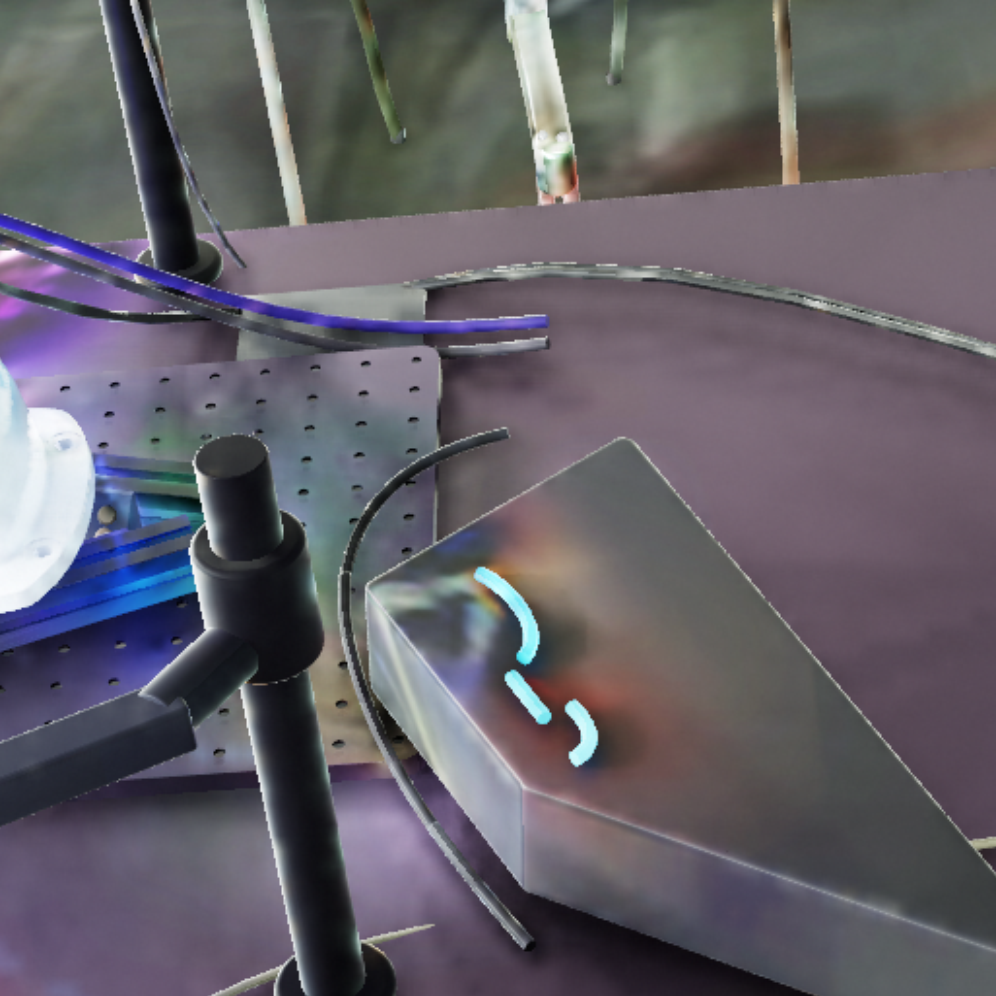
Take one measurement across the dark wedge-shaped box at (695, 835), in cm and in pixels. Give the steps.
Physical span ~ 13.1 cm
Edge pixels: (598, 918), (854, 703)
Span in the image = sqrt((854 - 598)**2 + (918 - 703)**2) = 334 px
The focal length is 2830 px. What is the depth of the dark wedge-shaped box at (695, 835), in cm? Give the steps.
Distance from the camera = focal length * physical span / span in the image = 2830 * 13.1 / 334 = 111.0 cm
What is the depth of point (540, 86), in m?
2.951
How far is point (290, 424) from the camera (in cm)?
138.0
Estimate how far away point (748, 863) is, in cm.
104.6
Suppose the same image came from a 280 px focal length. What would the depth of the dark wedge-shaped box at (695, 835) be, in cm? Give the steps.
Distance from the camera = focal length * physical span / span in the image = 280 * 13.1 / 334 = 11.0 cm
